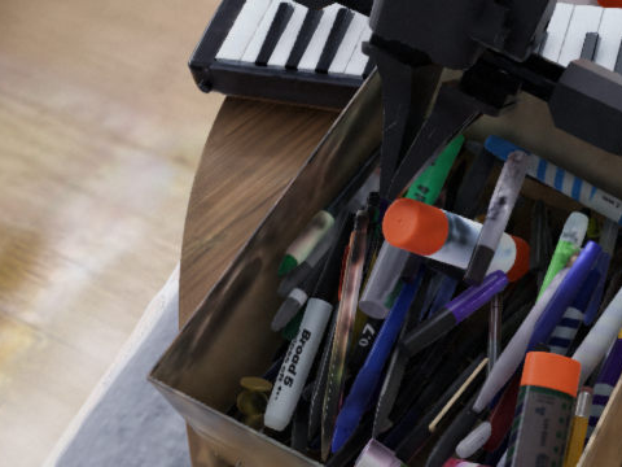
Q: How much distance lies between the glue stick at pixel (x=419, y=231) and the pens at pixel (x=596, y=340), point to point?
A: 101 millimetres
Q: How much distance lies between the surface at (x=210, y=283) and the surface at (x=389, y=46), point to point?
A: 224 millimetres
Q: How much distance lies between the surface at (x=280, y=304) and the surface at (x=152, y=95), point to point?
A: 1595 millimetres
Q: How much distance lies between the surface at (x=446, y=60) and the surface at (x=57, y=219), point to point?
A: 1646 millimetres
